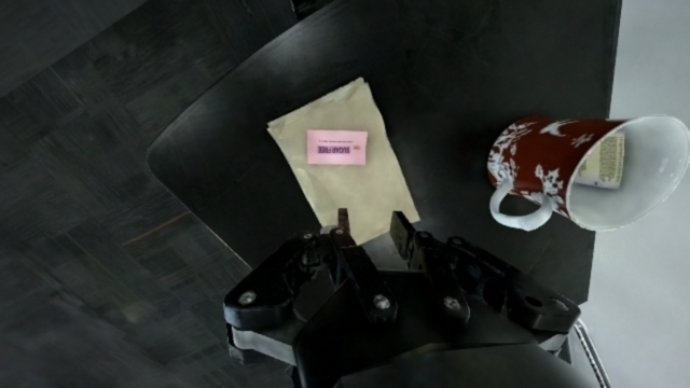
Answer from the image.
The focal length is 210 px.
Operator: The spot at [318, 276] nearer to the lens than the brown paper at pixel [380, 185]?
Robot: No
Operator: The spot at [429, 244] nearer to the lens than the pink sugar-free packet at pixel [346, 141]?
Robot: Yes
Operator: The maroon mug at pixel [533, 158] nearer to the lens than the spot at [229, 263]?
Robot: Yes
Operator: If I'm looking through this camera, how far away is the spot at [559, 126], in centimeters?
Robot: Approx. 19.0 centimeters
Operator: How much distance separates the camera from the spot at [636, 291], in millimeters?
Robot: Approx. 1009 millimeters
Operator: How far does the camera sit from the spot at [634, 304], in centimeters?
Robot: Approx. 104.9 centimeters
